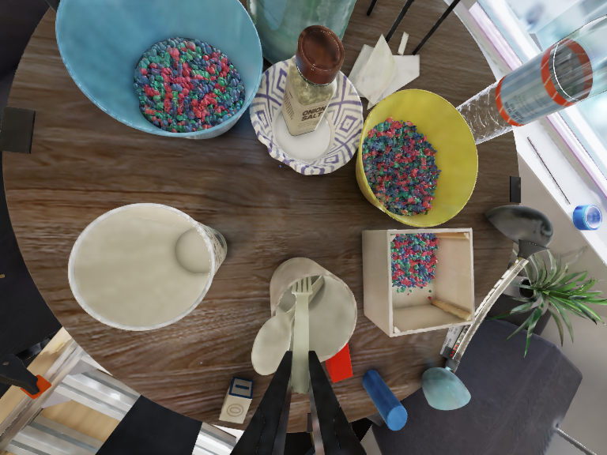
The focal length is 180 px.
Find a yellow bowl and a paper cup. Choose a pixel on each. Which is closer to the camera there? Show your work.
Yellow bowl: at (414, 189), depth ≈ 26.8 cm
Paper cup: at (136, 287), depth ≈ 15.6 cm
Compare the depths: 15.6 < 26.8
Closer to the camera: paper cup
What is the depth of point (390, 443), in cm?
92.9
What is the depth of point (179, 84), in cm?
21.5
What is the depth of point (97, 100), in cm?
16.3
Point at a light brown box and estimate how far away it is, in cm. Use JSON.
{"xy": [441, 289], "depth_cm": 28.9}
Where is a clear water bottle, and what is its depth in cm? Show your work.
Location: (528, 85)
Edges: (530, 59), (558, 110)
Apparent size = sqrt((558 - 530)^2 + (110 - 59)^2) = 58 px
True size ≈ 6.1 cm
Depth = focal length * true size / apparent size = 180 * 6.1 / 58 = 18.9 cm
